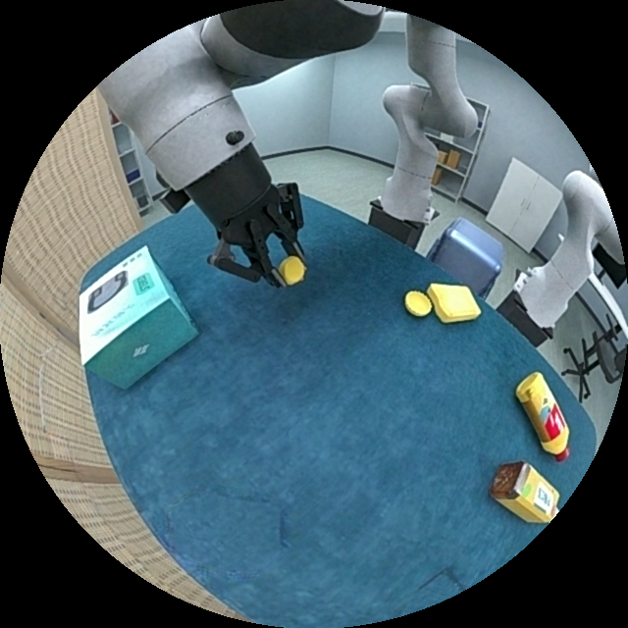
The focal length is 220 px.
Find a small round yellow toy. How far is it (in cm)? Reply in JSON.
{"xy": [287, 268], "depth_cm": 26.9}
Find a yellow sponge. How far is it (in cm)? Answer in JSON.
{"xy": [453, 307], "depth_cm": 32.7}
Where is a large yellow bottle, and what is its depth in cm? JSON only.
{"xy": [541, 395], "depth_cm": 19.5}
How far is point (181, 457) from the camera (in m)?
0.195
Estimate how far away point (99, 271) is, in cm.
38.9
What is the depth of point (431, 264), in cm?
43.3
